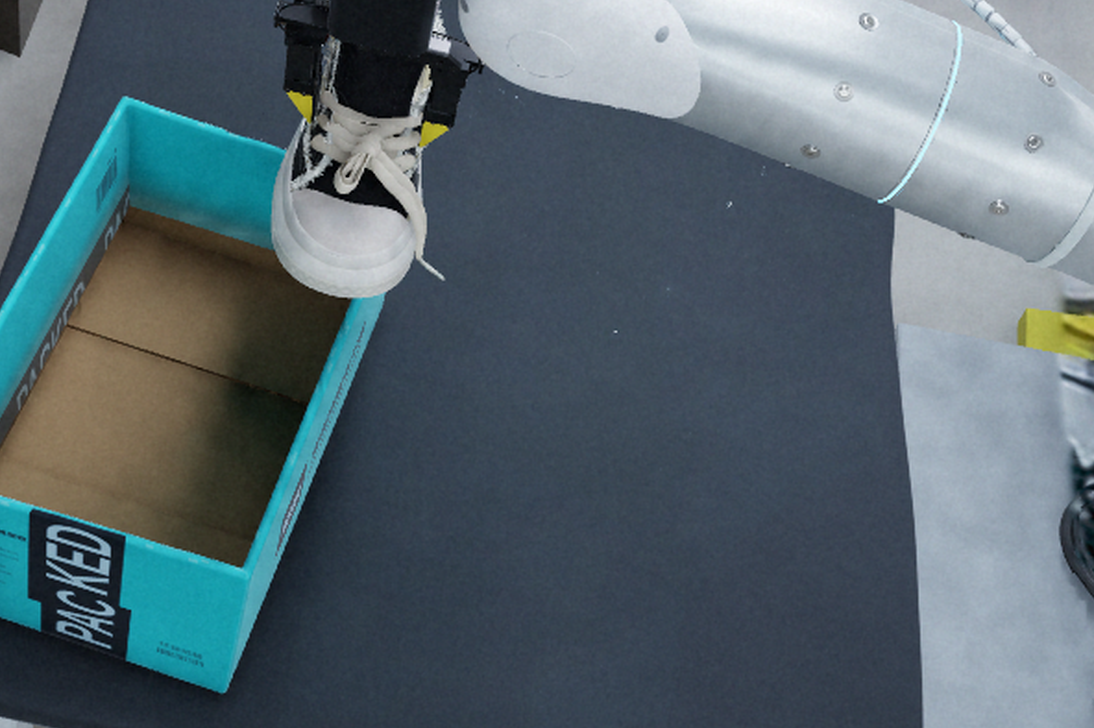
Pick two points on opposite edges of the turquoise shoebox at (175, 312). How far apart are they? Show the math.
Real size ≈ 37.9 cm
Opposite edges: (46, 633), (247, 137)
Size in pixels = √((247 − 46)² + (633 − 137)²) = 535 px
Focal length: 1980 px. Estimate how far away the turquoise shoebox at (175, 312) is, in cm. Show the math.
Depth = focal length × real size / size in pixels = 1980 × 37.9 / 535 = 140.3 cm
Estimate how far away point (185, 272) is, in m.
1.53
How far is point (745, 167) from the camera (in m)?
1.73
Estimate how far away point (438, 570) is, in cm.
141.2
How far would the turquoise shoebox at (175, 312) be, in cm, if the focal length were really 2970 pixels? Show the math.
Depth = focal length × real size / size in pixels = 2970 × 37.9 / 535 = 210.4 cm
